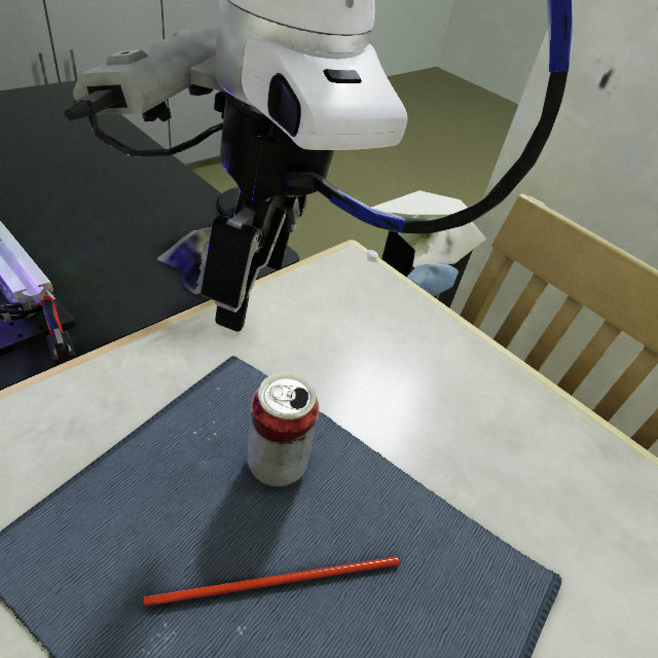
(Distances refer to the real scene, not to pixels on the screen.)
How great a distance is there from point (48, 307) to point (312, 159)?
484 millimetres

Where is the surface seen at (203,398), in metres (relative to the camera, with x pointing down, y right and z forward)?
(0.080, -0.145, 0.628)

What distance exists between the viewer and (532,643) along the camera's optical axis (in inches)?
19.15

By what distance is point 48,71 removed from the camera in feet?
5.95

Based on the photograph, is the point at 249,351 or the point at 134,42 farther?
the point at 134,42

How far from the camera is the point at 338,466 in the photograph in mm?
589

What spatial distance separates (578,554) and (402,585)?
7.61 inches

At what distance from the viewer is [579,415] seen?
0.70 meters

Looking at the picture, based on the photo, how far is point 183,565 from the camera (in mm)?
492

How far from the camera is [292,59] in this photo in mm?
283

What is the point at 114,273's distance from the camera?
0.81 m

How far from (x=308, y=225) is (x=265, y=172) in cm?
196.1

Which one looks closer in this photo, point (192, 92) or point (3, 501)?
point (192, 92)

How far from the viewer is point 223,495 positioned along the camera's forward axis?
54.6cm

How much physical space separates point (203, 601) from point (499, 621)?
0.27 metres

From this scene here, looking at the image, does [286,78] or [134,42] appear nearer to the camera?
[286,78]

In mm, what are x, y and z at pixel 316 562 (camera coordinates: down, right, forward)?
(219, -12, 511)
